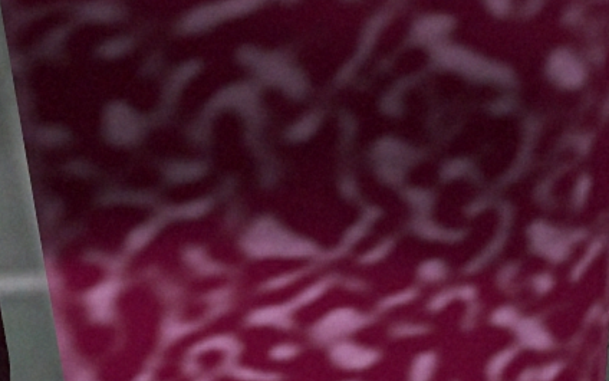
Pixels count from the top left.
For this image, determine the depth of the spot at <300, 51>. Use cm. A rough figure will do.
12 cm
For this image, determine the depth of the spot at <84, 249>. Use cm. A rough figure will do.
13 cm
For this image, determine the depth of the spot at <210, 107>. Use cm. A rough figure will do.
12 cm
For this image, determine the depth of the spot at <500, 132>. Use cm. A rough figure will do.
12 cm
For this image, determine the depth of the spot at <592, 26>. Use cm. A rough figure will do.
12 cm
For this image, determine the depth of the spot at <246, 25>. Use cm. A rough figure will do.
12 cm
